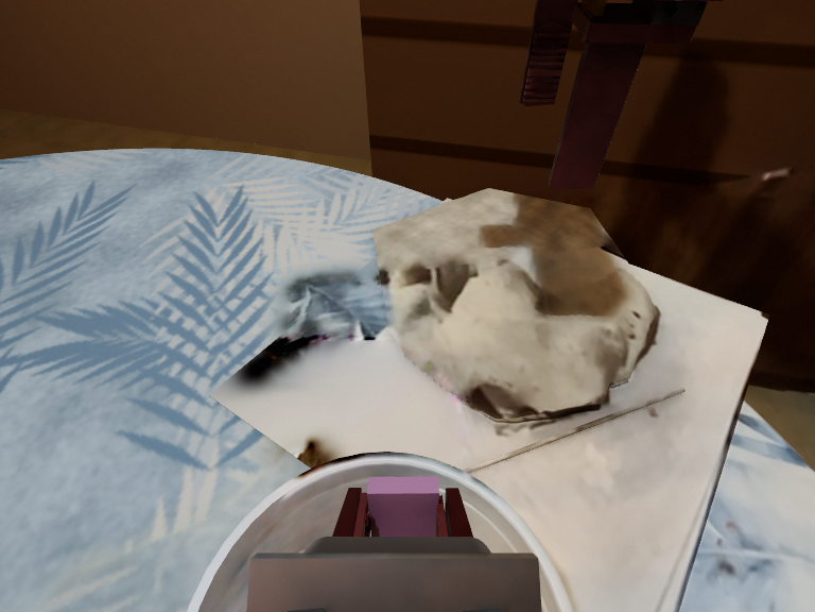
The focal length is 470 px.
1. hmm, the long thin strip at (657,398)... left of my hand or right?
(A) right
(B) left
A
2. Ignoring left-right and up-down, how far ahead of the fingers along the approach axis is the long thin strip at (657,398)?
(A) 30 mm
(B) 171 mm
(C) 96 mm
(D) 54 mm
B
